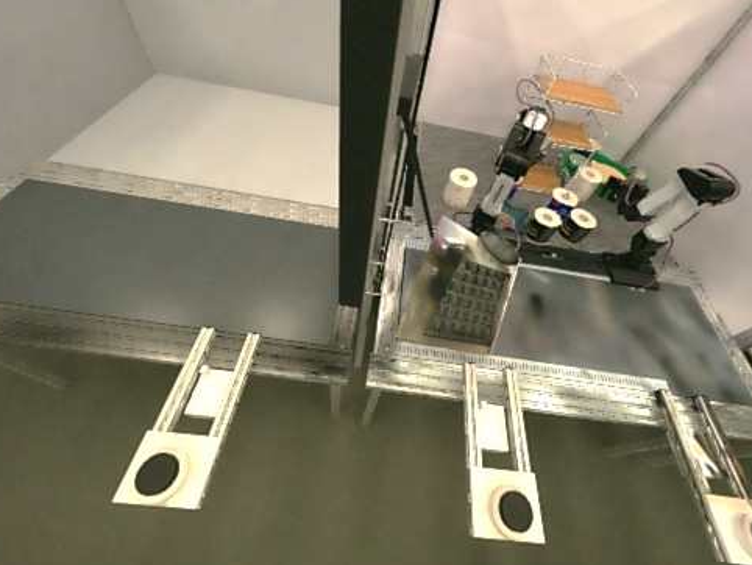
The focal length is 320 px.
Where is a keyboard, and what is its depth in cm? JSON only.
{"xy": [473, 323], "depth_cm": 58.2}
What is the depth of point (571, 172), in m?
1.558
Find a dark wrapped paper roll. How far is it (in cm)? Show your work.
Location: (539, 234)
Opposite edges: (532, 242), (553, 210)
Apparent span = sqrt((553 - 532)^2 + (242 - 210)^2) = 38 px
Actual span ≈ 14.2 cm
Distance from the camera = focal length * actual span / apparent span = 320 * 14.2 / 38 = 119.6 cm
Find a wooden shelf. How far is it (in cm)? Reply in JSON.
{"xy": [578, 97], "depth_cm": 117.9}
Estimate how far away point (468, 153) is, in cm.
157.4
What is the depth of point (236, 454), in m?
1.314
